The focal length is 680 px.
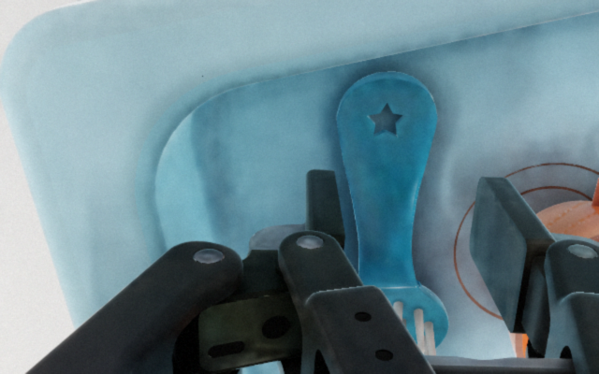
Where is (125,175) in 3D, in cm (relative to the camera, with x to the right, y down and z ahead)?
(-3.7, -0.2, 14.3)

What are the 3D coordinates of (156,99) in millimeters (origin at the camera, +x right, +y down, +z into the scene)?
(-29, -18, 137)

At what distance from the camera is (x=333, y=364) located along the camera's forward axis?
0.296 feet

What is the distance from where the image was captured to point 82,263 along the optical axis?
0.15 metres

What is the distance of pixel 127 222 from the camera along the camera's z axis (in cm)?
14.7

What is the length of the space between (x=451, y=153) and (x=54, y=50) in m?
0.12

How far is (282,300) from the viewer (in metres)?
0.12

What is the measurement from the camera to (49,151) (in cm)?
14.1

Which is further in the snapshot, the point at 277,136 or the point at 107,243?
the point at 277,136

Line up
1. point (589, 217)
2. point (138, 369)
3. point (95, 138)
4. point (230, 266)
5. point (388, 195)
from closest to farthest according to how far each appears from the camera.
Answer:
point (138, 369), point (230, 266), point (95, 138), point (589, 217), point (388, 195)

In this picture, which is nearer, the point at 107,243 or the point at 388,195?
the point at 107,243

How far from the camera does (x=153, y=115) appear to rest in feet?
0.45

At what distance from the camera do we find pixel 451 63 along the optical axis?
0.19 meters

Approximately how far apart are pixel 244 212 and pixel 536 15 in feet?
0.35

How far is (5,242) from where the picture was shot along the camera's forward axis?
0.842ft

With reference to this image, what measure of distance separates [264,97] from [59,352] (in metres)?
0.12
